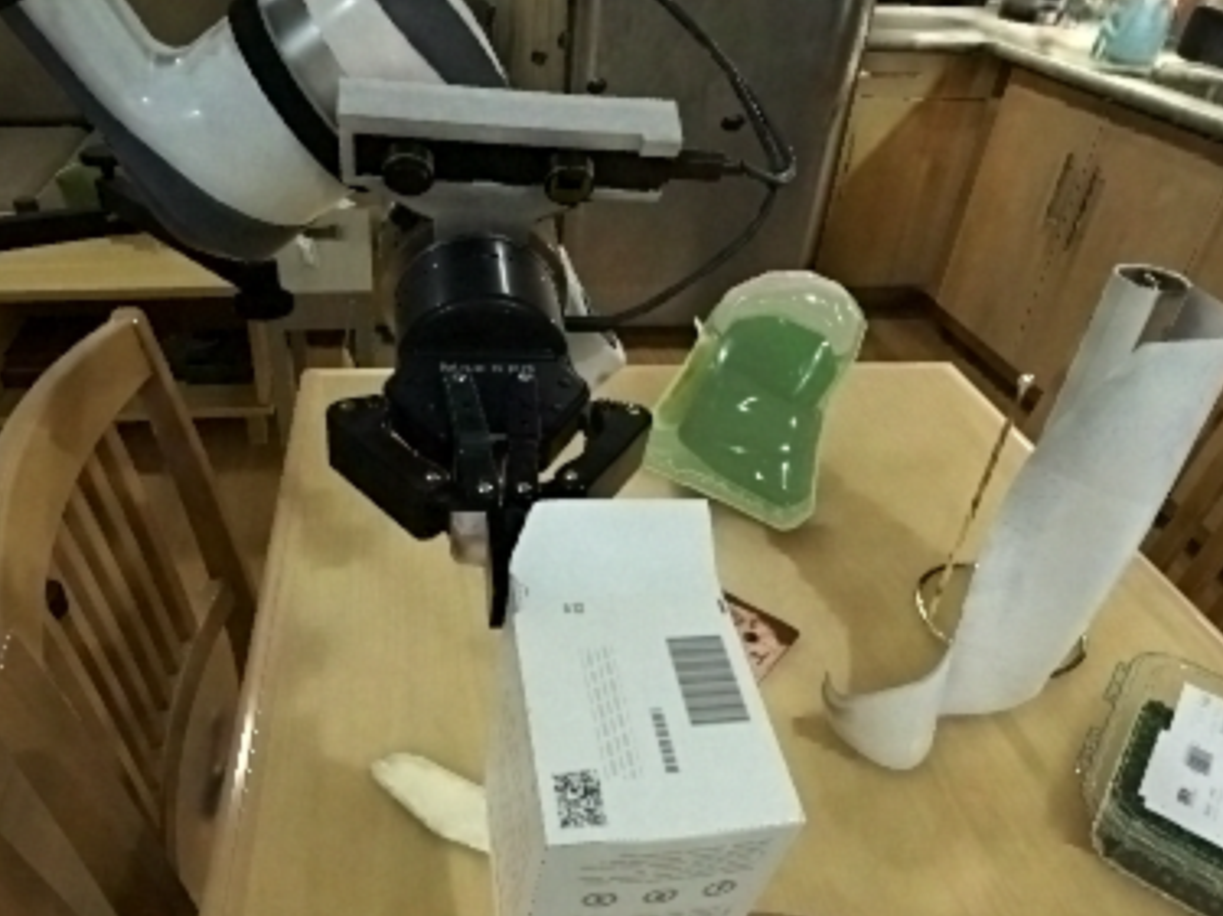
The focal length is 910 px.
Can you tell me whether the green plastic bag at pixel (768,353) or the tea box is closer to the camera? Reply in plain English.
That's the tea box.
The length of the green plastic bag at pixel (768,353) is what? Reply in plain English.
About 222mm.
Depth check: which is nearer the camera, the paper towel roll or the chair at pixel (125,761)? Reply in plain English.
I'd say the paper towel roll.
